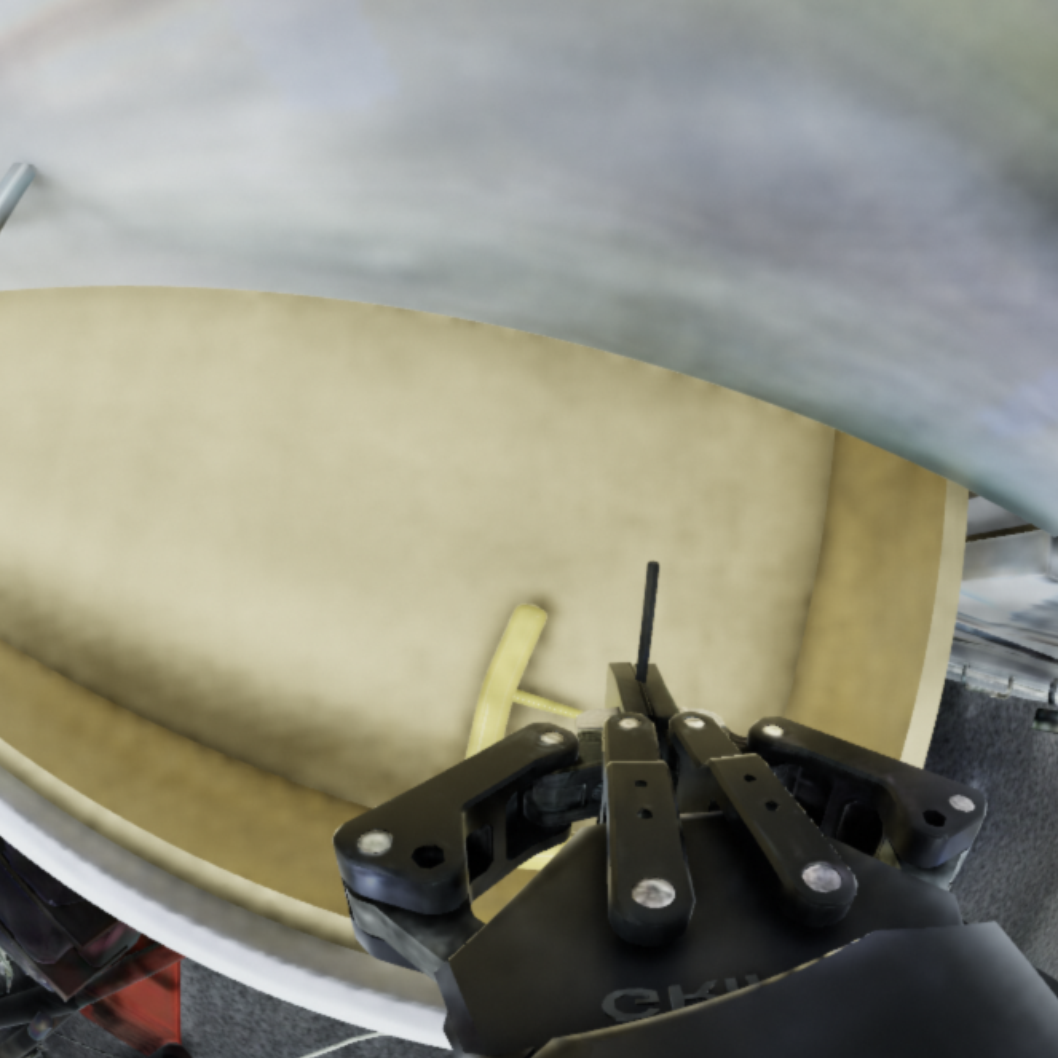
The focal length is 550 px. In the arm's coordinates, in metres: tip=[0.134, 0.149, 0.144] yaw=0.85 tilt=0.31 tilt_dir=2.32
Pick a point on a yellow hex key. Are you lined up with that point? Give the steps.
Yellow hex key: at (519, 632)
Where the gripper would land: (593, 664)
Gap right in the picture ≈ -0.033 m
Gap up in the picture ≈ 0.015 m
Picture right, in the arm's axes = (cos(yaw), sin(yaw)) = (cos(0.85), sin(0.85)) = (0.660, 0.751)
Picture up, in the arm's axes = (-sin(yaw), cos(yaw)) = (-0.751, 0.660)
Move = gap right × picture right + gap up × picture up = -0.033 × (0.660, 0.751) + 0.015 × (-0.751, 0.660) = (-0.033, -0.015) m
Goal = tip + move = (0.134, 0.149) + (-0.033, -0.015) = (0.101, 0.134) m
Distance to move = √((-0.033)² + (-0.015)²) = 0.036 m
Lined up (within 0.02 m)? 0.036 ≥ 0.02, so no
